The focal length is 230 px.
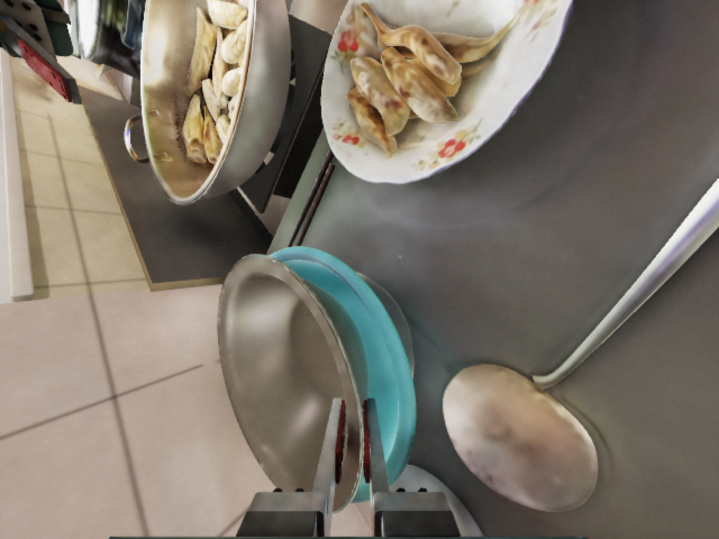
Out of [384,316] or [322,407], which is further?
[322,407]

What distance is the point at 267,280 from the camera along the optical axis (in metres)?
0.207

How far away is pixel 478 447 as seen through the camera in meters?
0.195

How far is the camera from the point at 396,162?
209 mm

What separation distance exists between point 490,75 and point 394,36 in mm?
86

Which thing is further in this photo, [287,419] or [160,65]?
[160,65]

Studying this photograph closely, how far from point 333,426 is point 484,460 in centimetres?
15.6

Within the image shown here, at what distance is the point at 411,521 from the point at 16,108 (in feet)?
2.844

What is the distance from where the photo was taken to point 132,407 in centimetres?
22.7

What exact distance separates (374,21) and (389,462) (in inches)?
14.09

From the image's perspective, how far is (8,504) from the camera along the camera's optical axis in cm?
15.9

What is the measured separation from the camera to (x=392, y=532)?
0.226 feet

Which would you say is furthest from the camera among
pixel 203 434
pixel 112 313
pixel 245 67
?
pixel 112 313

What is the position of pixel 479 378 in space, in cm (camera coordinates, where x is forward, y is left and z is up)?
(20.3, -10.7, -9.8)

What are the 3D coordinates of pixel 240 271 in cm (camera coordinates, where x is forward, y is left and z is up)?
(19.4, 10.1, -0.1)

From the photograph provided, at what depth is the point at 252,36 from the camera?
0.204m

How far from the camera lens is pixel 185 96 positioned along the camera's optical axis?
42.3cm
